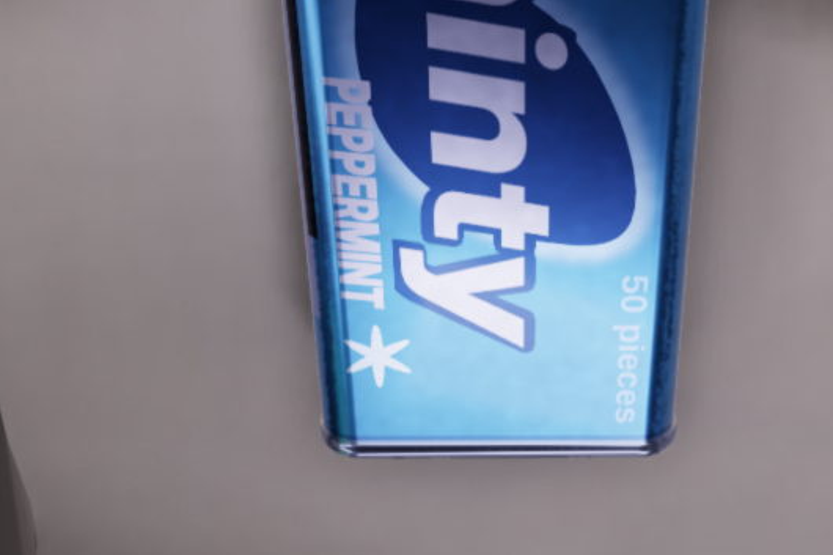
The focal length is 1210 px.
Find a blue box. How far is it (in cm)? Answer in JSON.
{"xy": [494, 13], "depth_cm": 10.7}
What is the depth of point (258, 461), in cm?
15.4
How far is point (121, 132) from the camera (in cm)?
13.2
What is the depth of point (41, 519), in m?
0.16
